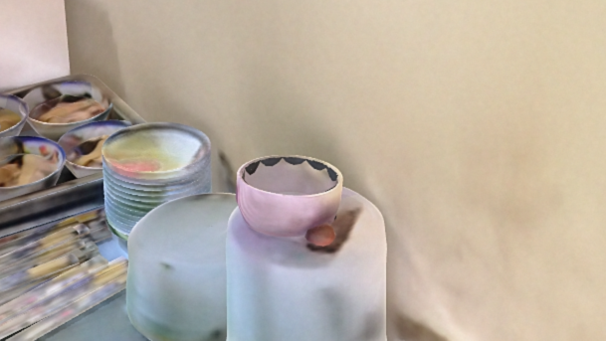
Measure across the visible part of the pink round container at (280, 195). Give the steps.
Actual size ≈ 9.3 cm
Endpoints: (235, 189), (339, 205)
Size in the image = sqrt((339 - 235)^2 + (205 - 189)^2) = 105 px
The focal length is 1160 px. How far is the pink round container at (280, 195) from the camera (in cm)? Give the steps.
Distance = focal length * actual size / size in the image = 1160 * 9.3 / 105 = 102.7 cm
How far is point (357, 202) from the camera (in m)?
1.08
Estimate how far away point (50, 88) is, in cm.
160.8
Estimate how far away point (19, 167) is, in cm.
141.8
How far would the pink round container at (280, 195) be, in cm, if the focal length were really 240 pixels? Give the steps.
Distance = focal length * actual size / size in the image = 240 * 9.3 / 105 = 21.3 cm
